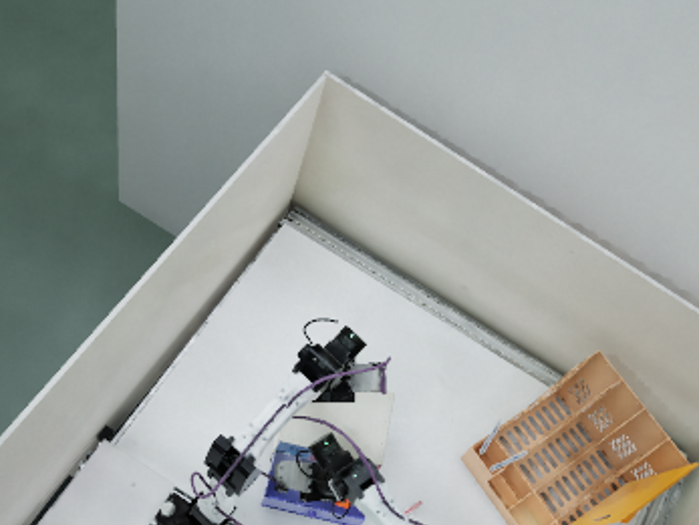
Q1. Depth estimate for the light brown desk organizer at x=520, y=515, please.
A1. Roughly 2.39 meters

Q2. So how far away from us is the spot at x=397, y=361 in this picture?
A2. Roughly 2.51 meters

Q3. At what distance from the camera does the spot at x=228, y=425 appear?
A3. Roughly 2.36 meters

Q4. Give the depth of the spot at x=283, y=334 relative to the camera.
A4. Roughly 2.48 meters

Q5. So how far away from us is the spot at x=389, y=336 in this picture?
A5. Roughly 2.53 meters

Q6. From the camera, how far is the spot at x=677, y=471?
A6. Roughly 2.22 meters

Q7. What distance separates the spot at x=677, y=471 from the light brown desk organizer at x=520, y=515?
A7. Roughly 0.38 meters

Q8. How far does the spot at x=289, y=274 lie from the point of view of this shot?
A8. Roughly 2.56 meters

